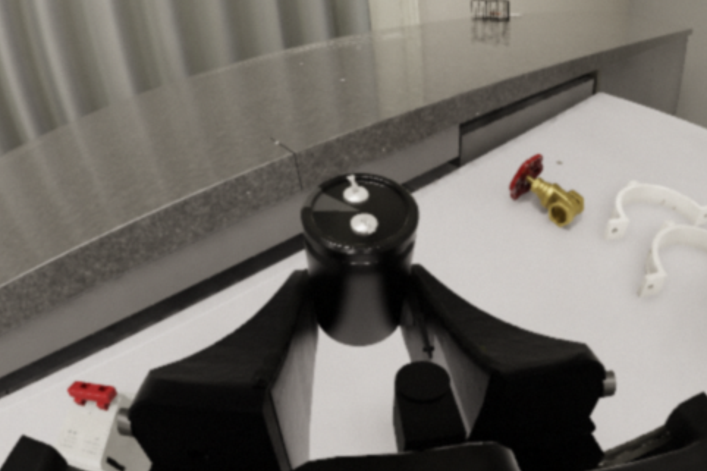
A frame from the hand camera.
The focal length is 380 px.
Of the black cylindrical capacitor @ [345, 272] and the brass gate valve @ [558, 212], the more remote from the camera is the brass gate valve.
